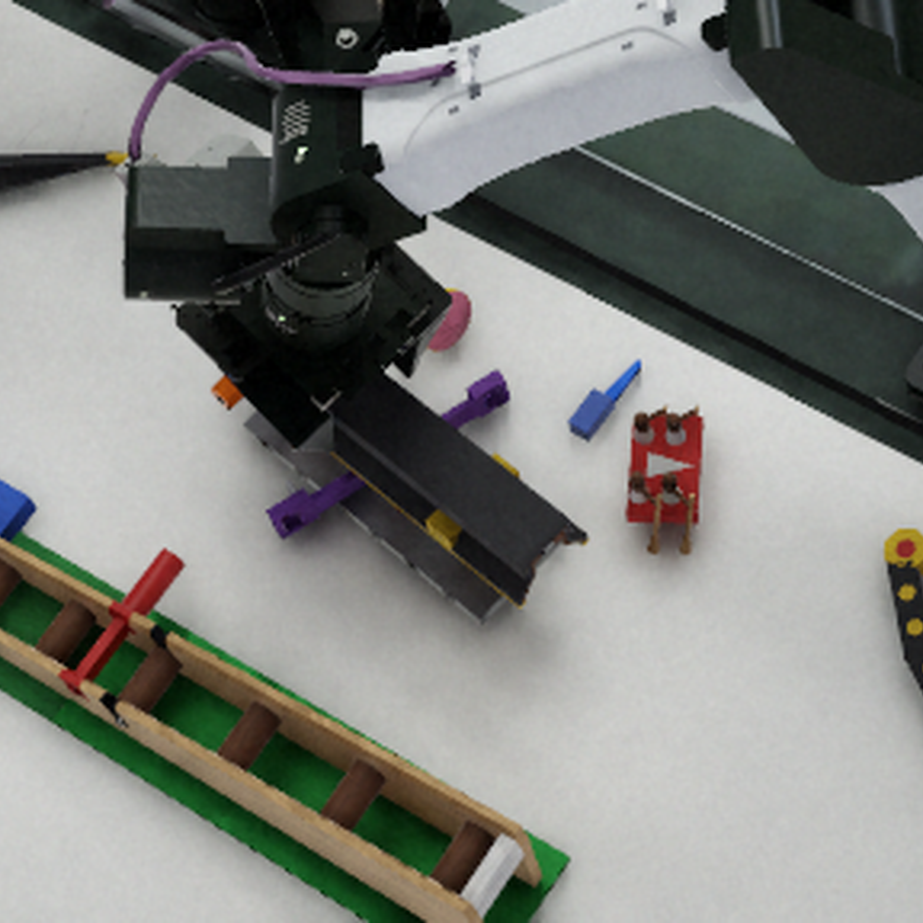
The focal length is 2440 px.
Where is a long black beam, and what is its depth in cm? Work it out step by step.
Pixel: (520, 514)
Opposite edges: (426, 499), (472, 442)
Span in the image = sqrt((472 - 426)^2 + (499 - 442)^2) = 73 px
Real span ≈ 4.1 cm
Depth = focal length * real span / span in the image = 2440 * 4.1 / 73 = 137.0 cm
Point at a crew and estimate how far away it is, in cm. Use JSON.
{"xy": [671, 482], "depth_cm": 136.1}
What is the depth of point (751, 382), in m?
1.431
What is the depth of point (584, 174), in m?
1.520
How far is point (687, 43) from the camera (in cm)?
102.4
